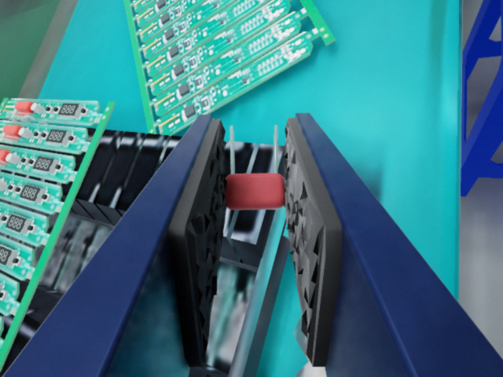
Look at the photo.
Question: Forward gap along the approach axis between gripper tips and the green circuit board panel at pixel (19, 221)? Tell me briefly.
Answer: Something like 6.6cm.

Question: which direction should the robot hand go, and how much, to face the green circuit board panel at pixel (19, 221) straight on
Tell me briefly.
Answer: That's 12.3cm left and 6.0cm down.

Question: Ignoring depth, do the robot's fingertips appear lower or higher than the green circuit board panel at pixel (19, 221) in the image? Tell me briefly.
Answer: In the image, the robot's fingertips appear higher than the green circuit board panel at pixel (19, 221).

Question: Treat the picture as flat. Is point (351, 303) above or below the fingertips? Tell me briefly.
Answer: In the picture, point (351, 303) is below the fingertips.

